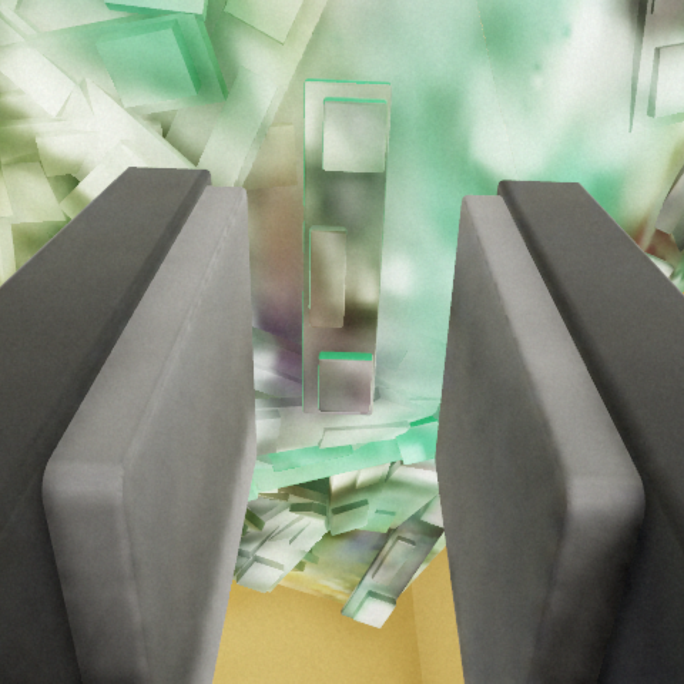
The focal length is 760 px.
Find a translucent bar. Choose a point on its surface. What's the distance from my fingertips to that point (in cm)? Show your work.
Where the fingertips would meet: at (350, 335), depth ≈ 6.7 cm
Translucent bar: at (356, 193), depth ≈ 8.1 cm
Forward = object depth - fingertip depth = 8.1 - 6.7 = 1.4 cm
Right of the fingertips ≈ 0.0 cm
Down from the fingertips ≈ -1.5 cm
Total distance = sqrt(forward^2 + right^2 + down^2) = sqrt(1.4^2 + 0.0^2 + (-1.5)^2) = 2.1 cm
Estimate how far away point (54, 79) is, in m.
0.072
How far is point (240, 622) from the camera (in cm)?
15.3
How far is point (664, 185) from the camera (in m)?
0.104
